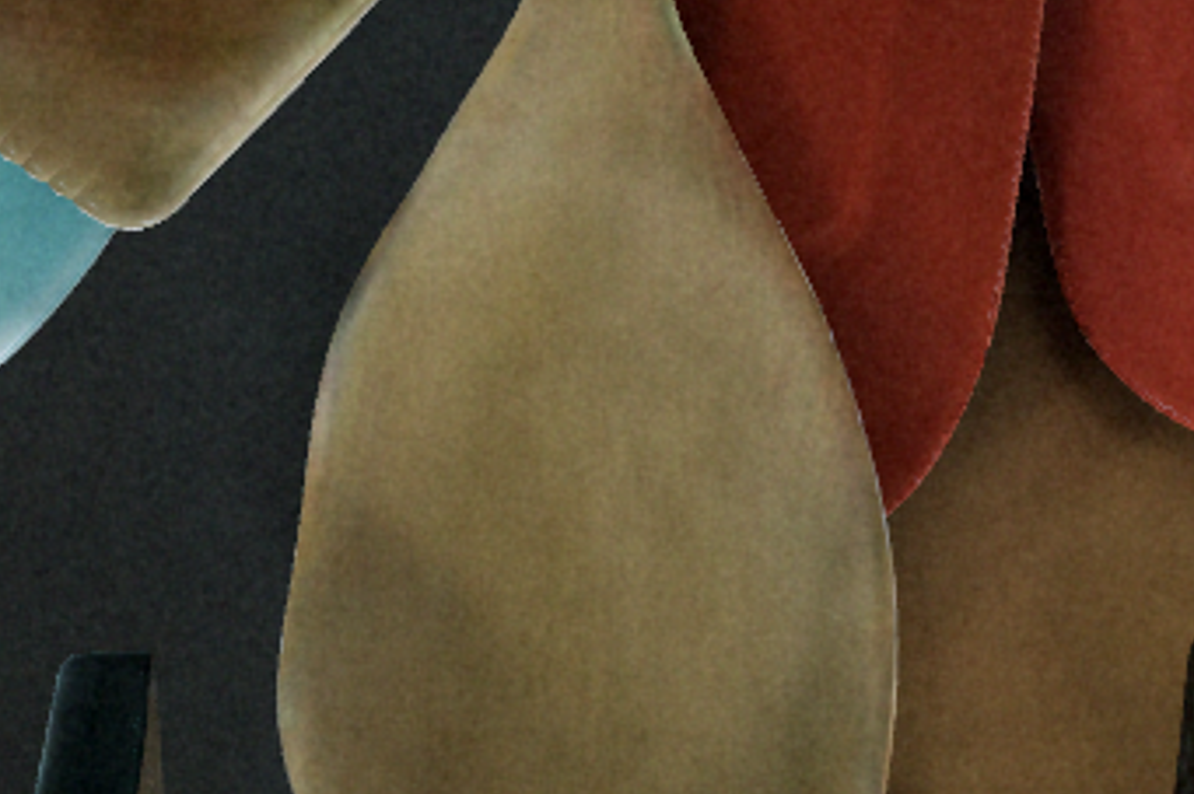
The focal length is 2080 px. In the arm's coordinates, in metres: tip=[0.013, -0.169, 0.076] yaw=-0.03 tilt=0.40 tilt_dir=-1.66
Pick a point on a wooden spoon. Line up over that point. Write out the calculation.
Wooden spoon: at (505, 536)
Going straight down, the gripper lands at: (572, 223)
Gap right in the image ≈ -0.007 m
Gap up in the image ≈ -0.019 m
Image right, in the arm's axes = (cos(yaw), sin(yaw)) = (cos(-0.03), sin(-0.03)) = (1.000, -0.030)
Image up, in the arm's axes = (-sin(yaw), cos(yaw)) = (0.030, 1.000)
Move = gap right * image right + gap up * image up = -0.007 * (1.000, -0.030) + (-0.019) * (0.030, 1.000) = (-0.008, -0.019) m
New position = tip + move = (0.013, -0.169) + (-0.008, -0.019) = (0.005, -0.188) m
Length of the move = sqrt((-0.008)^2 + (-0.019)^2) = 0.021 m
Lined up before the move (within 0.02 m)? 0.021 >= 0.02, so no
